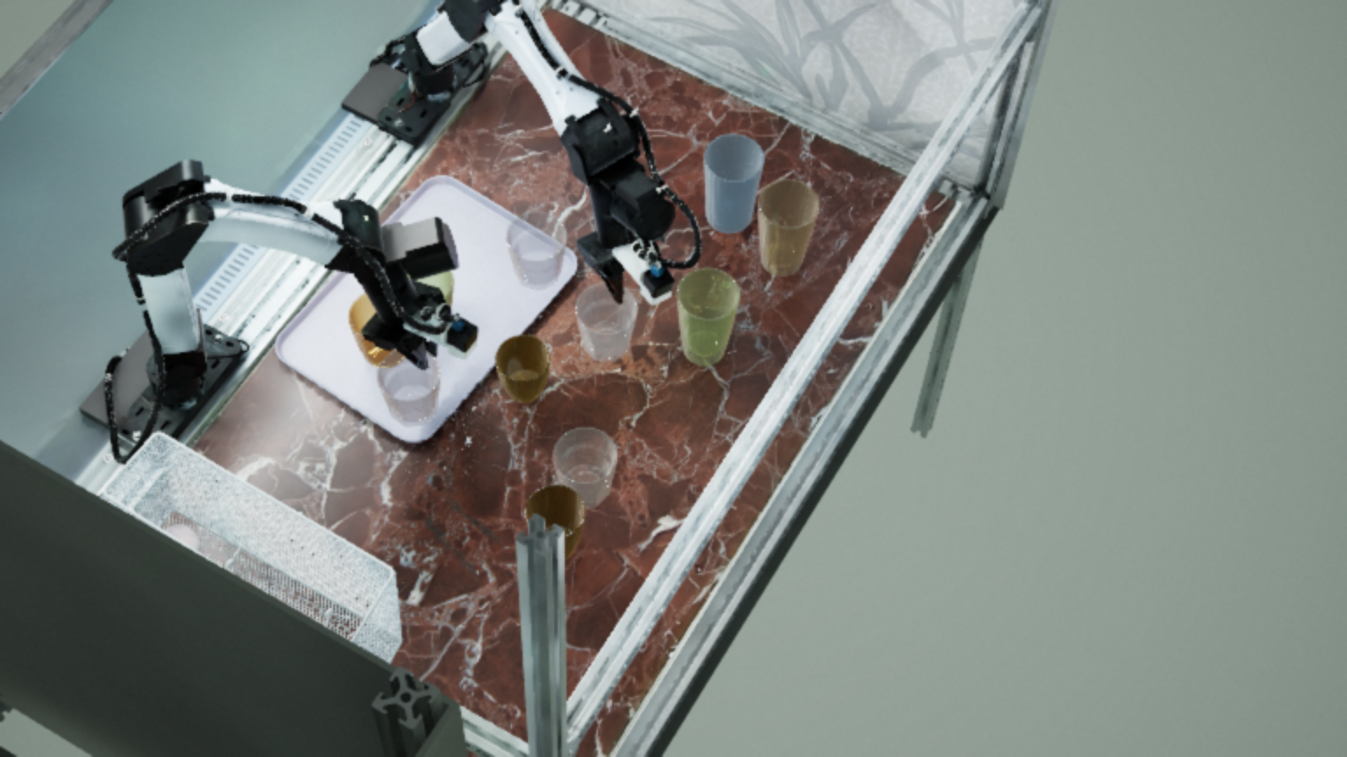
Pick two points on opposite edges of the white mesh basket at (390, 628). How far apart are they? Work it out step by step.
Physical span ≈ 35.9 cm
Edges: (127, 462), (399, 619)
Apparent span = √((399 − 127)² + (619 − 462)²) = 314 px
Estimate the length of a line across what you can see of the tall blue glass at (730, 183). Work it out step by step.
Physical span ≈ 7.6 cm
Edges: (705, 183), (759, 183)
Apparent span = 759 − 705 = 54 px
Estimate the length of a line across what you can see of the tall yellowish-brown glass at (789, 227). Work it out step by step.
Physical span ≈ 7.3 cm
Edges: (759, 227), (813, 227)
Apparent span = 813 − 759 = 54 px
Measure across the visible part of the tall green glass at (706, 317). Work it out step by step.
Physical span ≈ 7.4 cm
Edges: (679, 317), (734, 317)
Apparent span = 734 − 679 = 55 px
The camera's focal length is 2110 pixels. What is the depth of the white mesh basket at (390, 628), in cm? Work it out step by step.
Depth = focal length × physical span ÷ apparent span = 2110 × 35.9 ÷ 314 = 241.2 cm
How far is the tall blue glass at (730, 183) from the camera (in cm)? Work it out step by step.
Depth = focal length × physical span ÷ apparent span = 2110 × 7.6 ÷ 54 = 297.0 cm
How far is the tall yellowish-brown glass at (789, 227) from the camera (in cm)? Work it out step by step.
Depth = focal length × physical span ÷ apparent span = 2110 × 7.3 ÷ 54 = 285.2 cm
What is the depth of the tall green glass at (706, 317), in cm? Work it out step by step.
Depth = focal length × physical span ÷ apparent span = 2110 × 7.4 ÷ 55 = 283.9 cm
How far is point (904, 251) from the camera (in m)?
3.015
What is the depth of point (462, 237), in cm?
300.0
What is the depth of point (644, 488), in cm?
281.1
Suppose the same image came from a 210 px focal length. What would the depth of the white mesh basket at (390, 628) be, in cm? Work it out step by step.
Depth = focal length × physical span ÷ apparent span = 210 × 35.9 ÷ 314 = 24.0 cm
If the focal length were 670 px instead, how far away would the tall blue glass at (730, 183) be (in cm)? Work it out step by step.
Depth = focal length × physical span ÷ apparent span = 670 × 7.6 ÷ 54 = 94.3 cm
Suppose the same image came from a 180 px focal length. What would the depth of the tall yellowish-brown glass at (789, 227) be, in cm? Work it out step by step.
Depth = focal length × physical span ÷ apparent span = 180 × 7.3 ÷ 54 = 24.3 cm
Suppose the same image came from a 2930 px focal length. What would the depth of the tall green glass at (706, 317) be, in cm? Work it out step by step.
Depth = focal length × physical span ÷ apparent span = 2930 × 7.4 ÷ 55 = 394.2 cm
